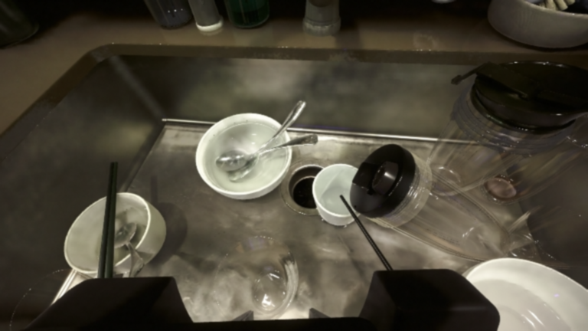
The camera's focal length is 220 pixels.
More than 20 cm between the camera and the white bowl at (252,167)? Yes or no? yes
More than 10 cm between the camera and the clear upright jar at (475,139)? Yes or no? yes
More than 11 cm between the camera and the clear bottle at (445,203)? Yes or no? yes
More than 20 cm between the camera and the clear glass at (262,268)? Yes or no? yes
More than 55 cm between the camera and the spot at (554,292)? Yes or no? no
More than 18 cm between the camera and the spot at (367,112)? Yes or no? yes
